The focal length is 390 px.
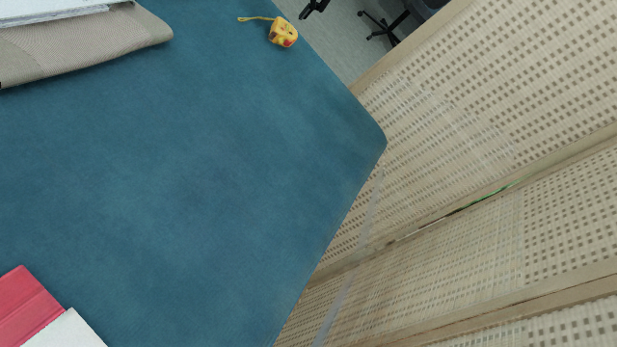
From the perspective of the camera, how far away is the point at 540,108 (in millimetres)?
981

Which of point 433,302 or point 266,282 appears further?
point 433,302

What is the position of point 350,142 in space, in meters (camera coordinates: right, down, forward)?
(0.103, -0.077, 0.963)

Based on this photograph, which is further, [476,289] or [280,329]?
[476,289]

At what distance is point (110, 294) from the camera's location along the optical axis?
43.5 centimetres

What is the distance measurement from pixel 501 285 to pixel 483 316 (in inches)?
3.39

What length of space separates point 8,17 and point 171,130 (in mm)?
240

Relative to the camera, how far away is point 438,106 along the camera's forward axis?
1076 millimetres

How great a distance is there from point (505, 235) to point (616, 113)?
39.7 centimetres

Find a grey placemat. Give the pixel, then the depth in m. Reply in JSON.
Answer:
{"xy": [134, 30], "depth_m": 0.629}

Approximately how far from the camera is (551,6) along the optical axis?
0.88 m

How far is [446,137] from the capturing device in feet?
3.62

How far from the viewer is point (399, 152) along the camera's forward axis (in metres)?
1.18

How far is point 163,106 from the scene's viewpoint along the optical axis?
626 millimetres

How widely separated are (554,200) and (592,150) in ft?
0.62

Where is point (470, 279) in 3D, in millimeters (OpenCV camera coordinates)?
(347, 225, 838)

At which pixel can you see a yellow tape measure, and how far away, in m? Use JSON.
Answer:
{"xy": [280, 29], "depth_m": 0.950}

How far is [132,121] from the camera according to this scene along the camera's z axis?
572mm

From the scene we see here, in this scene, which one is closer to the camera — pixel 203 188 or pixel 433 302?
pixel 203 188
